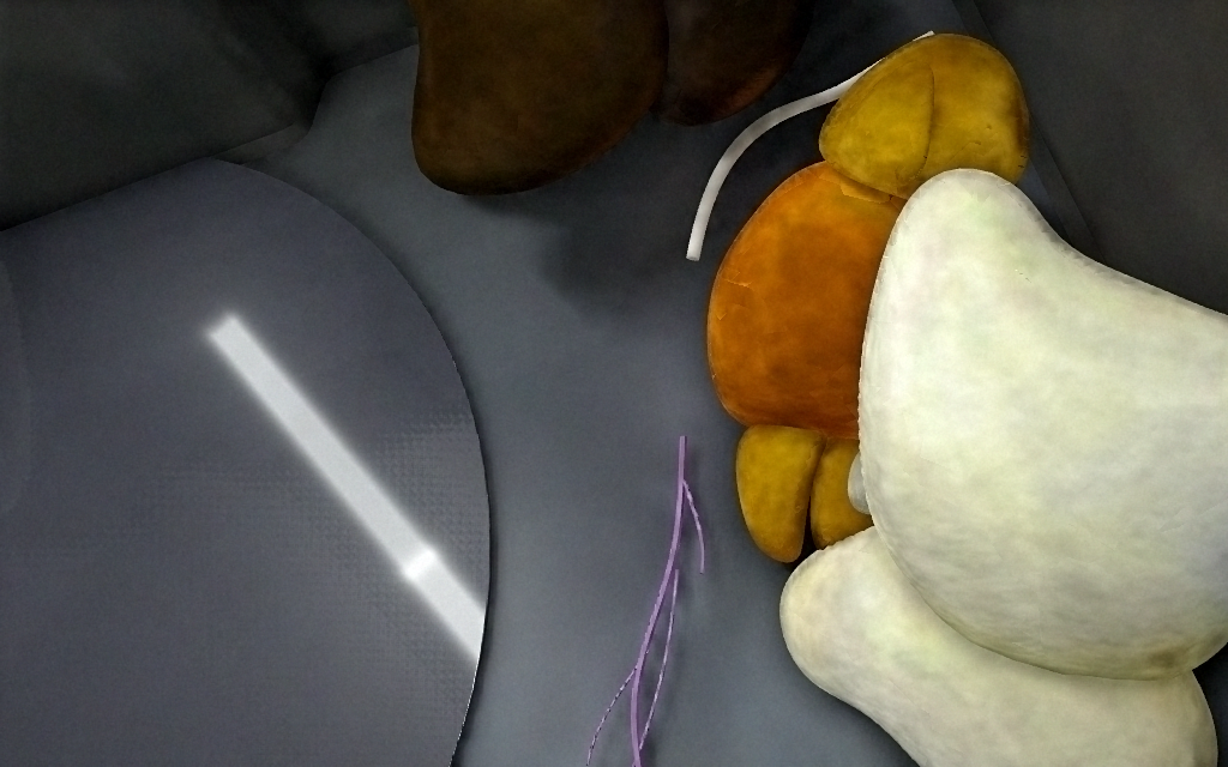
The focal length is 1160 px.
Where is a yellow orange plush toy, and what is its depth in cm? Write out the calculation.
Location: (792, 403)
Edges: (737, 480), (926, 33)
Size in pixels = √((926 - 737)² + (480 - 33)²) = 485 px
Physical size ≈ 5.7 cm
Depth = focal length × physical size / size in pixels = 1160 × 5.7 / 485 = 13.6 cm
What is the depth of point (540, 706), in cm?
15.1
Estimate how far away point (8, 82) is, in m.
0.171
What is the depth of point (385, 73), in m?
0.195
